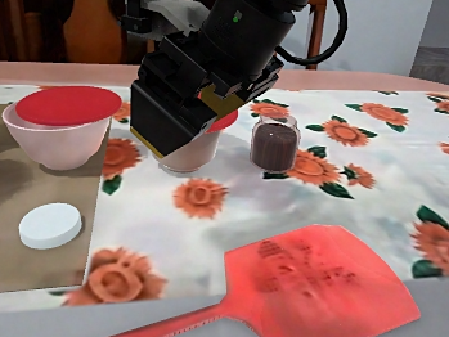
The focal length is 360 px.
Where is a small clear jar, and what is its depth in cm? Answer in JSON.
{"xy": [283, 139], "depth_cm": 46.9}
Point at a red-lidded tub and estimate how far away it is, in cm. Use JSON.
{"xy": [73, 98], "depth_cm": 47.5}
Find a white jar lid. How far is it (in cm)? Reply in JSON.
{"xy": [63, 219], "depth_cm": 36.3}
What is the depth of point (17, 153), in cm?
49.0
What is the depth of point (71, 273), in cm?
31.9
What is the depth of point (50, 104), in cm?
45.1
